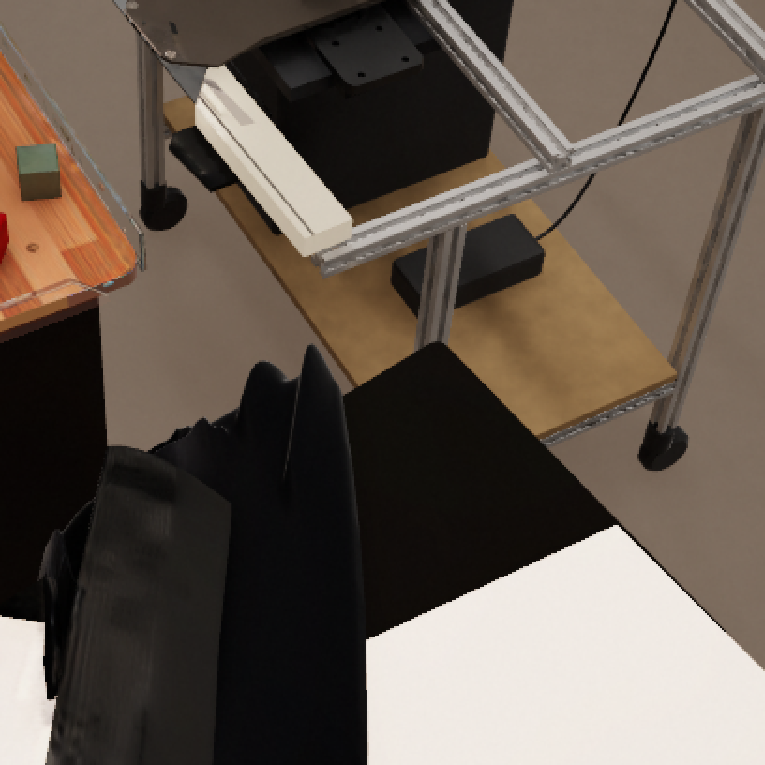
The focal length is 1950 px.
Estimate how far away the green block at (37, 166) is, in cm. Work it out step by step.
Real size ~ 3.9 cm
Endpoints: (35, 144), (41, 198)
Size in the image = sqrt((41 - 35)**2 + (198 - 144)**2) = 54 px
Distance = focal length * real size / size in the image = 1950 * 3.9 / 54 = 140.8 cm
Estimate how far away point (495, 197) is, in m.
1.464
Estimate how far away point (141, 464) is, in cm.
129.2
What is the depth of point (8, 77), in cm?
149.7
